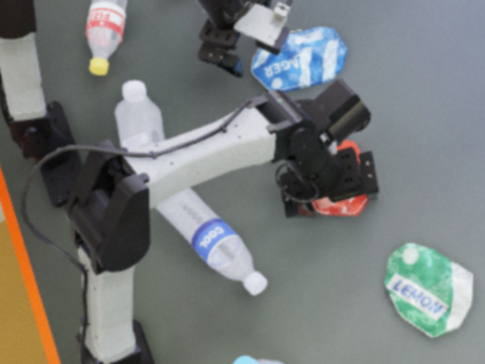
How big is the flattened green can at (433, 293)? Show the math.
Actual span ≈ 13.8 cm
Endpoints: (388, 263), (466, 315)
Span in pixels = √((466 − 388)² + (315 − 263)²) = 94 px
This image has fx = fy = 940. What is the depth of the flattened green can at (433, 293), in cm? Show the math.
Distance = focal length × actual span / span in pixels = 940 × 13.8 / 94 = 138.0 cm
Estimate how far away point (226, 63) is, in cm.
145.1
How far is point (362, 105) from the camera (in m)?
1.23
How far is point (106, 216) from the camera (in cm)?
105.1
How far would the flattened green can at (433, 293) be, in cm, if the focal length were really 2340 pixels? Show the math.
Distance = focal length × actual span / span in pixels = 2340 × 13.8 / 94 = 343.5 cm
